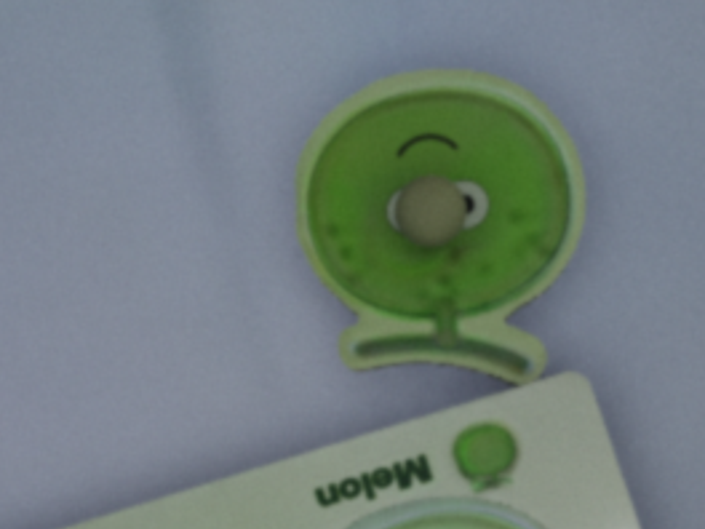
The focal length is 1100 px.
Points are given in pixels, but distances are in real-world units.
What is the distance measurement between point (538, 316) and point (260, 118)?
6.5 cm

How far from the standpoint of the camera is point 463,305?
19.9 centimetres

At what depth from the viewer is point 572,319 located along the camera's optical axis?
0.200 metres

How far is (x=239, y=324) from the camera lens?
206mm

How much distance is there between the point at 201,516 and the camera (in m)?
0.193

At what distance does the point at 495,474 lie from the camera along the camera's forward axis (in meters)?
0.189

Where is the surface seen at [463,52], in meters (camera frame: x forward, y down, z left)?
(0.214, -0.039, -0.021)

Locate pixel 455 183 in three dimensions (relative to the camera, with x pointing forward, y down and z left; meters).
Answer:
(0.205, -0.014, -0.019)

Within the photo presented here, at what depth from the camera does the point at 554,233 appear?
0.659ft

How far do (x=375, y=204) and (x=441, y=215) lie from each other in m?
0.018

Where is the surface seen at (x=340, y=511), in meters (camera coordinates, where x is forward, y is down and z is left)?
(0.191, 0.044, 0.002)

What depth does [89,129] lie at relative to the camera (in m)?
0.218

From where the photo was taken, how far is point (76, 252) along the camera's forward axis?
0.697 ft

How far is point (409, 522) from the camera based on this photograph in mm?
192
